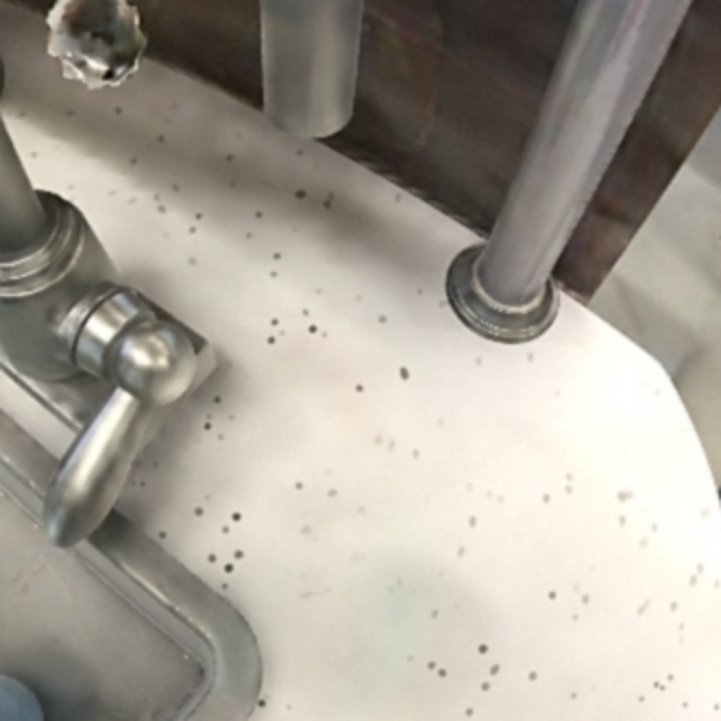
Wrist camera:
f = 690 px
The tap lever at pixel 149,356 lies at roughly 7.2 inches from the camera.
In camera coordinates, pixel 208,475 has a depth of 8.8 inches.
The tap lever at pixel 149,356 lies at a distance from pixel 66,602 of about 5.7 inches.
